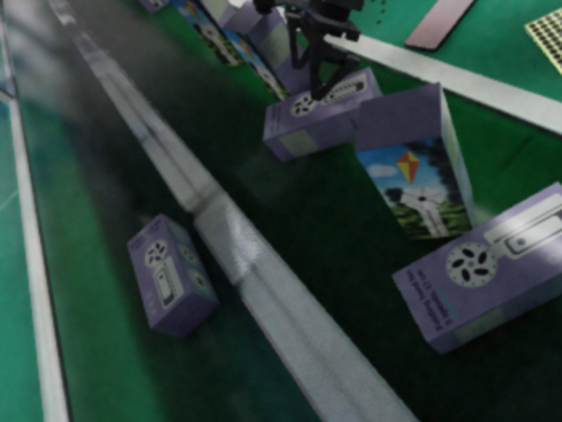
**Give me the depth of the phone near 440,23.
[A] 0.219 m
[B] 0.371 m
[C] 0.129 m
[D] 0.629 m**
D

**Give me the depth of the point at 321,123.
[A] 0.362 m
[B] 0.601 m
[C] 0.218 m
[D] 0.997 m**
B

**Give me the depth of the point at 490,195.
[A] 0.464 m
[B] 0.805 m**
A

